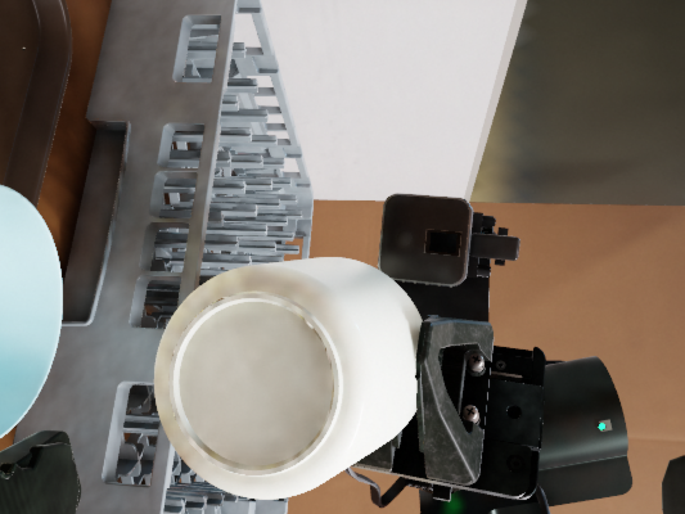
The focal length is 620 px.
the point at (x=36, y=321) depth (from camera) ... 33.1cm
the point at (x=576, y=433) depth (from camera) ... 32.9cm
the point at (x=432, y=244) depth (from camera) ... 31.3cm
the point at (x=462, y=93) depth (from camera) ... 81.1cm
the point at (x=495, y=388) depth (from camera) ... 26.8cm
the point at (x=401, y=88) depth (from camera) ... 80.8cm
the point at (x=607, y=315) distance from viewpoint ... 102.7cm
